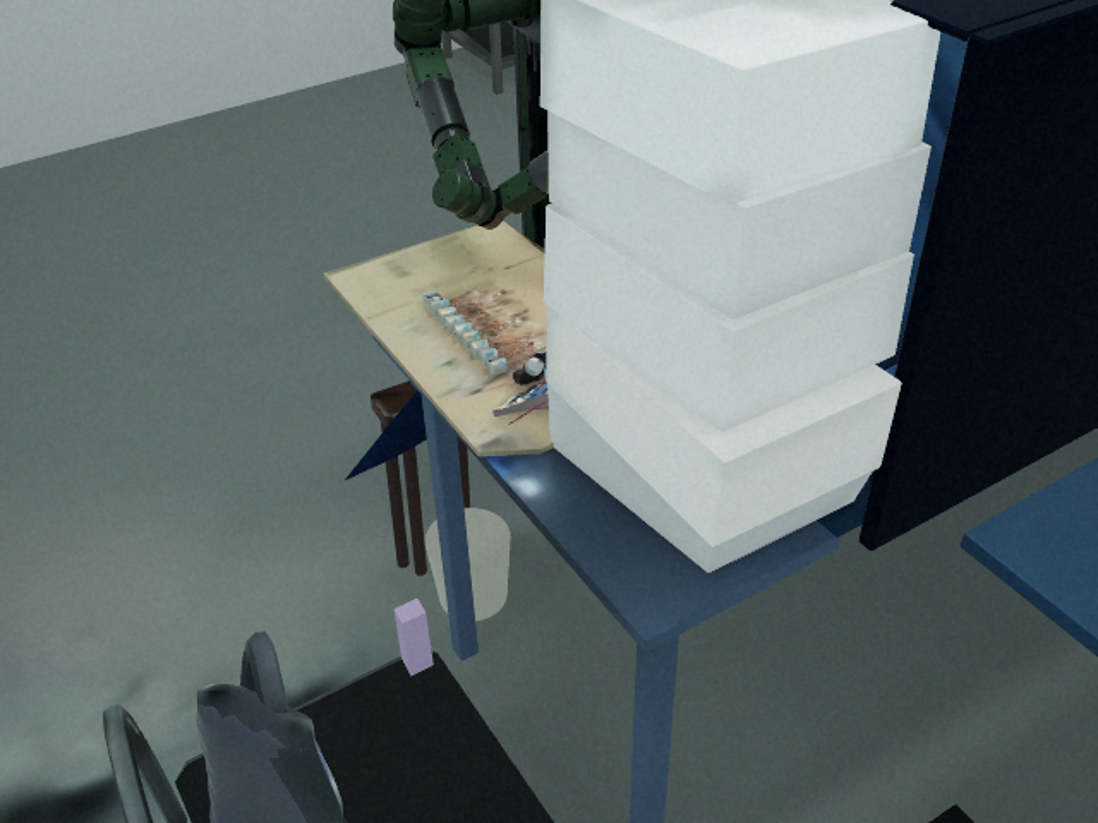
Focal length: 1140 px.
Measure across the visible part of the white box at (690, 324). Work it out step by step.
Actual size: about 41.3 cm
Opposite edges: (549, 306), (895, 352)
Apparent size = sqrt((895 - 549)^2 + (352 - 306)^2) = 349 px
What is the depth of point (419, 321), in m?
1.827
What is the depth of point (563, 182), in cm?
131.8
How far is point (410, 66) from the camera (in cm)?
197.4
